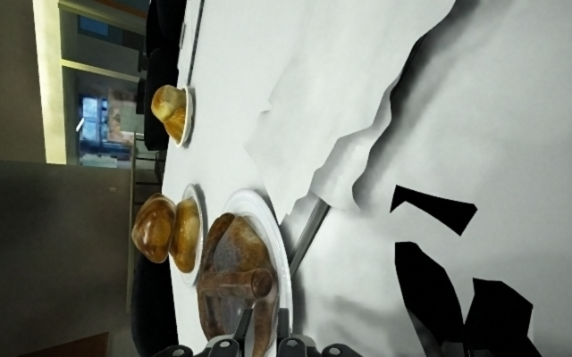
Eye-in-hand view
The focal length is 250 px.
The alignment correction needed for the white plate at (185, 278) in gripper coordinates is 7 in to the left and 3 in down.
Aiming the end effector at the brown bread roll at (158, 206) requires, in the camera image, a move up.
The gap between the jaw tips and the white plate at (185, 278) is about 15 in.
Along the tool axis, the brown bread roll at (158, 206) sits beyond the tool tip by 10 in.
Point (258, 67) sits 10 in from the gripper's fingertips.
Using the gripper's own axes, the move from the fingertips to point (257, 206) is 1 in to the left, 3 in up and 3 in forward.
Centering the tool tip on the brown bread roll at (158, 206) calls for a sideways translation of 8 in to the left.
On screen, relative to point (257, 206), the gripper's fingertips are lower.
